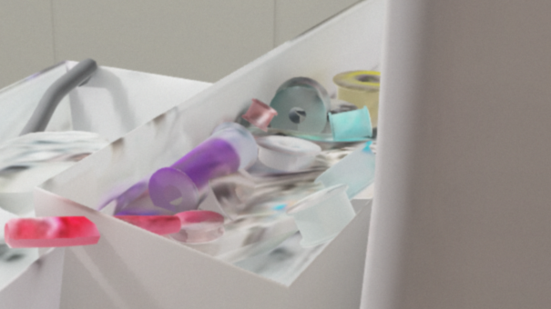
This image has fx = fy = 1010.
1. Please report the distance between the lens and the translucent bobbin at 315,228. [centimeters] Digits only.
25.7
2. Does the camera see the red rod at 48,229 at a greater distance than the white bobbin at 288,159?
No
3. Estimate the camera's range to point 427,201. [centimeters] Digits only.
10.8
4. Which object has the greater depth, the small red cylinder at 260,115 or the small pink disc at 204,230?
small red cylinder
5. Is the purple thread spool at 220,147 less than 60 cm from the camera?
Yes
